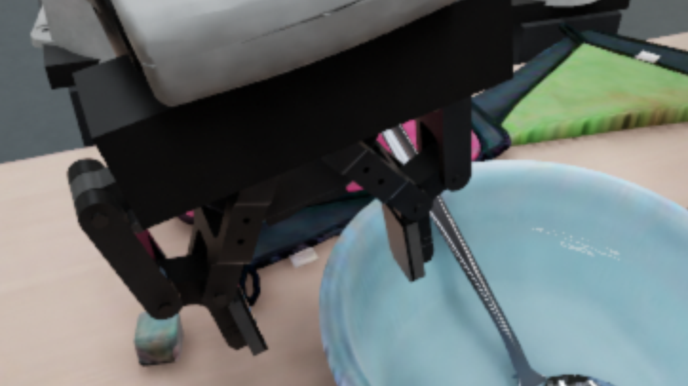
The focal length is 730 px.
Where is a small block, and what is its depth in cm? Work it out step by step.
Position in the image: (168, 333)
Edges: (133, 338), (182, 341)
Size in the image = √((182 − 133)² + (341 − 338)²) = 49 px
Actual size ≈ 2.9 cm
Distance = focal length × actual size ÷ size in the image = 730 × 2.9 ÷ 49 = 43.2 cm
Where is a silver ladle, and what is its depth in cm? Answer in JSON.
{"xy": [464, 259], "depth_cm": 45.8}
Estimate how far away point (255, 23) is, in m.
0.125
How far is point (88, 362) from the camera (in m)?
0.466
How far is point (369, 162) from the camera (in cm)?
25.3
